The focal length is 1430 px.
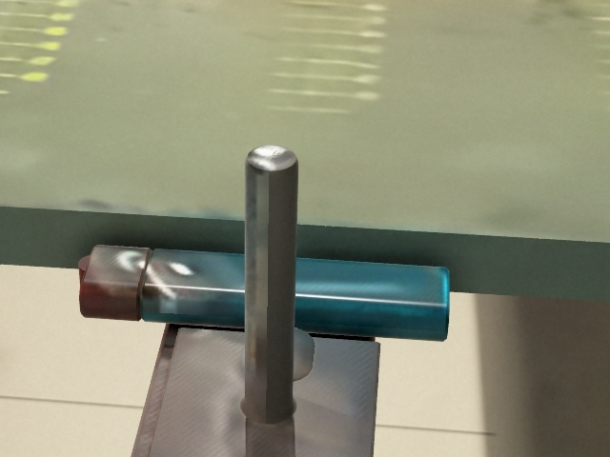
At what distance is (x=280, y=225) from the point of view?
289 mm

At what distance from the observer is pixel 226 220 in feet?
1.188

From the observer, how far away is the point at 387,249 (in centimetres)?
36.4

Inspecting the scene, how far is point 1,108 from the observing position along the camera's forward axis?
0.404 meters

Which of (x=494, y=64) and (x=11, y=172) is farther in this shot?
(x=494, y=64)

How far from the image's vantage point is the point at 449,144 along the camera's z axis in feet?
1.296

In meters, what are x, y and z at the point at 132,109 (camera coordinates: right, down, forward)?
(-0.049, -0.034, 0.406)

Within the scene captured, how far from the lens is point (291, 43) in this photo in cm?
44.1

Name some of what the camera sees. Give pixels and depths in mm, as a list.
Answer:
- teal bar (161, 295): 348 mm

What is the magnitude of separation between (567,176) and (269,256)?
0.121m

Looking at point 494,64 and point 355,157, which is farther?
point 494,64

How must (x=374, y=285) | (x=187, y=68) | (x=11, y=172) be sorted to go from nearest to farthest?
(x=374, y=285) → (x=11, y=172) → (x=187, y=68)

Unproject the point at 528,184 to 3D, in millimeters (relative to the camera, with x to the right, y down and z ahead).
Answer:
(59, -12, 380)

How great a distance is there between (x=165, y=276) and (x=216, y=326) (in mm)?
18

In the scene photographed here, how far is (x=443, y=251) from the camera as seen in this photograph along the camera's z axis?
0.364 m

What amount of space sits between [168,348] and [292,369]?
0.045m

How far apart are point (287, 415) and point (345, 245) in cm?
6.0

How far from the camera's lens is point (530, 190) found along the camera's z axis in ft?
1.237
